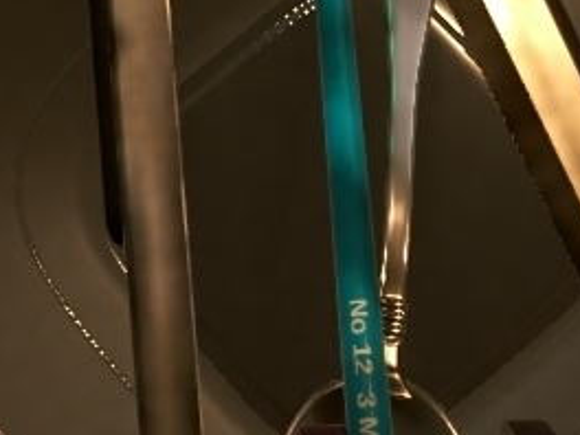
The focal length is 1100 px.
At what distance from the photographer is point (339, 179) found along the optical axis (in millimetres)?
202

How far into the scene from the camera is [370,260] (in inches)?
7.57

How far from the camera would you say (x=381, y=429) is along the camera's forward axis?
0.569 ft

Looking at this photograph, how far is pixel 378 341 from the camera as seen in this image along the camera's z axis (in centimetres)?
18.3

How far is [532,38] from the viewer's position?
0.140m
